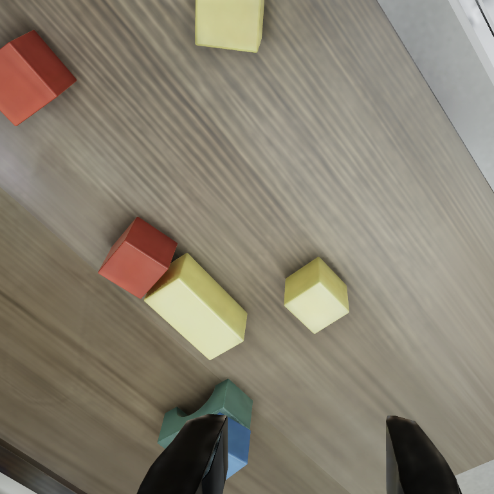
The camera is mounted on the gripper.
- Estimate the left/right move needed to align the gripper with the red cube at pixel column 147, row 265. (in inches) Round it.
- 4 in to the left
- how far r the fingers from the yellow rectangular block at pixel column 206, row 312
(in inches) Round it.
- Approximately 6 in
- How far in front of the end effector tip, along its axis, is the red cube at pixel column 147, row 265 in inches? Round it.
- Approximately 5 in
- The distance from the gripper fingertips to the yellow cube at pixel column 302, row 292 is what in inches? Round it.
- Approximately 6 in
